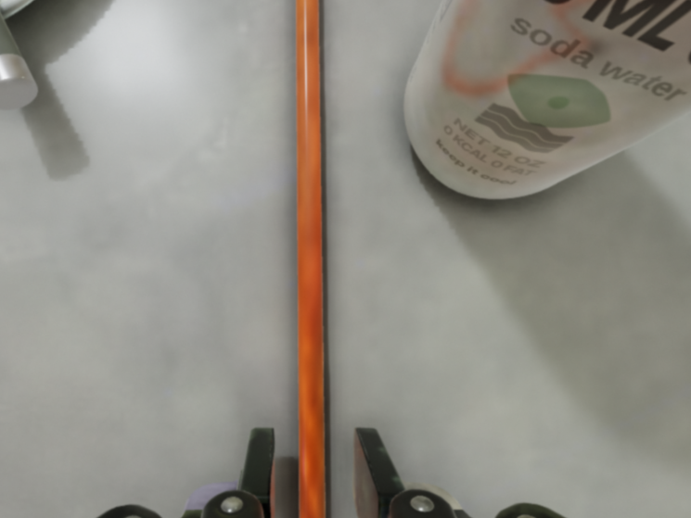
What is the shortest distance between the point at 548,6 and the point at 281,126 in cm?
9.9

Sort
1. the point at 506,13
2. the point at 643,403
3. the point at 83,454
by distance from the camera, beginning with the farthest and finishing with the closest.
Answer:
the point at 643,403, the point at 83,454, the point at 506,13

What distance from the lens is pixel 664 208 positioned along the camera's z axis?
0.581ft

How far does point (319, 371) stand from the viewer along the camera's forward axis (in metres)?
0.145

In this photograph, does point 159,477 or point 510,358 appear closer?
point 159,477

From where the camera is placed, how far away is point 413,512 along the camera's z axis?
9.0 cm

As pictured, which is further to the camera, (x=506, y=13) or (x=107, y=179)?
(x=107, y=179)

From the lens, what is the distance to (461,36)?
110 millimetres

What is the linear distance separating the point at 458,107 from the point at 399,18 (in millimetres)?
75

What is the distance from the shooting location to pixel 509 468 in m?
0.156

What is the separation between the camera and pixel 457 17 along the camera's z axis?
110 millimetres

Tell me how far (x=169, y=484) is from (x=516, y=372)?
121mm

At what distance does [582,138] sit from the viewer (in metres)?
0.111

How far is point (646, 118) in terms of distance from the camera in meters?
0.101

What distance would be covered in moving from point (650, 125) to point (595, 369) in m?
0.090

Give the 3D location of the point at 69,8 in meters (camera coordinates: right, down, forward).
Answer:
(-0.105, -0.094, 0.161)

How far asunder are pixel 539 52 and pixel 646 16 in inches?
0.75

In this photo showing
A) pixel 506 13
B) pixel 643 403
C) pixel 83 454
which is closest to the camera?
pixel 506 13

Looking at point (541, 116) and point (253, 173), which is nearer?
point (541, 116)

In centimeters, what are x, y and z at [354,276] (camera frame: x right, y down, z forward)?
(0.2, 0.6, 15.9)

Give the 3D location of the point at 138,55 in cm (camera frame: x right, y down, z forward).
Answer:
(-7.8, -7.5, 16.2)

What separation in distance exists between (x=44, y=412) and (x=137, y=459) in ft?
0.115

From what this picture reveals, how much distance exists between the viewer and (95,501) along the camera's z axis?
137 mm
